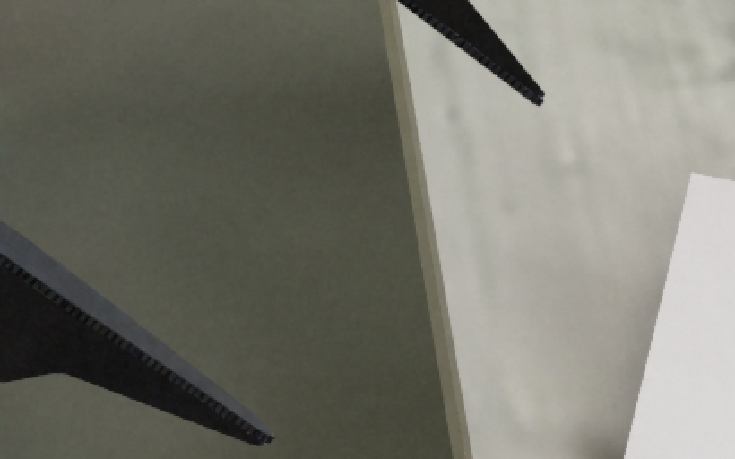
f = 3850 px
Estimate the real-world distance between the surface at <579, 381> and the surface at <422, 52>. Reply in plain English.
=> Around 7.8 cm, point to point.
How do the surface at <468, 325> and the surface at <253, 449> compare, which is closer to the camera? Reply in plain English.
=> The surface at <468, 325>, it seems.
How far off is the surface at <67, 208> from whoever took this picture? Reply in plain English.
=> 184.6 cm or so.
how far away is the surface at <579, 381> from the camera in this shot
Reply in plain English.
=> That's 58.8 cm.
